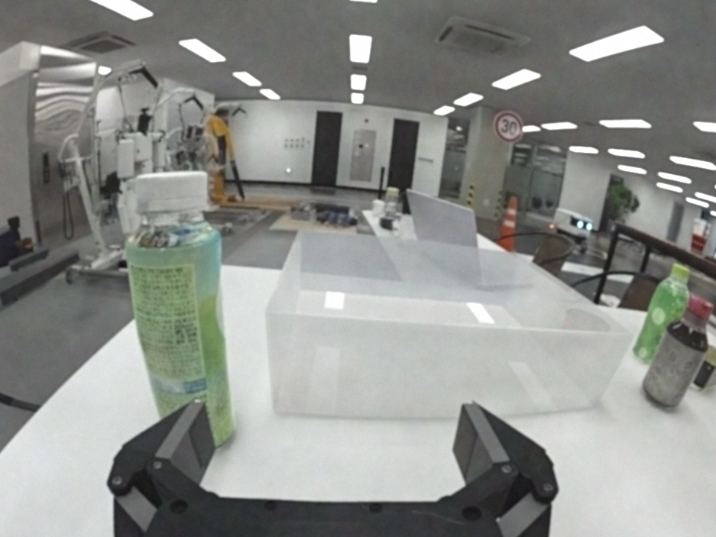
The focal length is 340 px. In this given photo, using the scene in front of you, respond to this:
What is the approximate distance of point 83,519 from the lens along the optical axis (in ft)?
0.385

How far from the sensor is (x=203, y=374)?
6.98 inches

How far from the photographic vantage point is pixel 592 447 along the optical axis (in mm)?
228

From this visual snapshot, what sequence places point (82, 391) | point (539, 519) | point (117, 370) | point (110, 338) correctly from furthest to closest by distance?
point (110, 338) → point (117, 370) → point (82, 391) → point (539, 519)

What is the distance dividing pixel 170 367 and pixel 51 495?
137 mm

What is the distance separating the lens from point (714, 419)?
0.242 m

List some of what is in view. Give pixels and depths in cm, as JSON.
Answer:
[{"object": "dark bottle", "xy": [668, 368], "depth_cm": 27.0}, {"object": "white bin", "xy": [449, 308], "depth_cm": 48.4}, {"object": "white capped bottle", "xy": [171, 306], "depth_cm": 15.6}]

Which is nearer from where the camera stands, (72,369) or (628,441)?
(628,441)

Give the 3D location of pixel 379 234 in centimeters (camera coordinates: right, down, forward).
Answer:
(9.0, -14.5, 143.5)

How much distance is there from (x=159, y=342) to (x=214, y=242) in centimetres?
6.2

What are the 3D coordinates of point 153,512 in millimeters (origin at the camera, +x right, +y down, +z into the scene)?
(-60, 70, 69)

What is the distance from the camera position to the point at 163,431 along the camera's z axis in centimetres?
10.2

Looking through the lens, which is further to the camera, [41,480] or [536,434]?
[536,434]

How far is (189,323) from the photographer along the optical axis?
164 millimetres

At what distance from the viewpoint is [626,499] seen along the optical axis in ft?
0.546

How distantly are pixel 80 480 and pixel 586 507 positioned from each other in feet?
1.178

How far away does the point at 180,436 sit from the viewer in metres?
0.100

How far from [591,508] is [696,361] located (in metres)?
0.239
